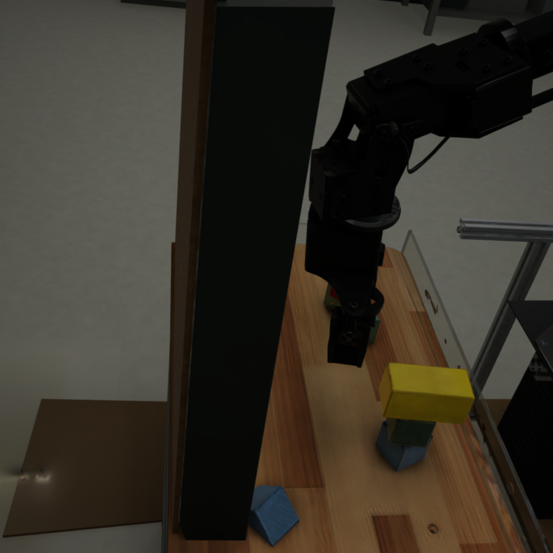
Given 98 centimetres, is the yellow block at (x=448, y=392) nearer the camera than that?
A. Yes
B. No
A
Can you tell if the green block at (x=400, y=430) is closer to the camera than point (x=368, y=169)?
A. Yes
B. No
B
90 centimetres: is the blue block at (x=280, y=517) farther than that from the camera?
A. No
B. Yes
A
I'd like the distance from the camera to point (x=338, y=269).
A. 62.2 centimetres
B. 43.7 centimetres
B
